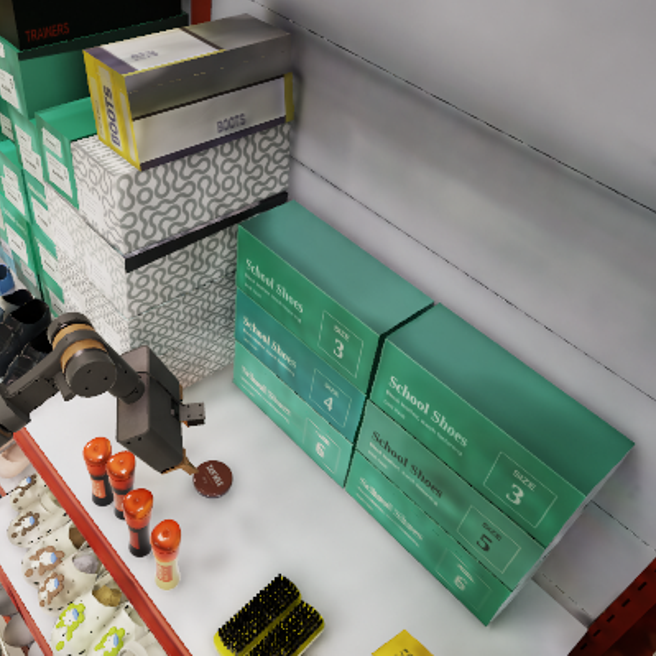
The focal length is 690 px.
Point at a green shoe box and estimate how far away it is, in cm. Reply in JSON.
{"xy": [462, 515], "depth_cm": 95.2}
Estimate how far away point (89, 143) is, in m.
0.956
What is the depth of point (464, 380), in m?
0.876
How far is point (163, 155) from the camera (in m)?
0.922
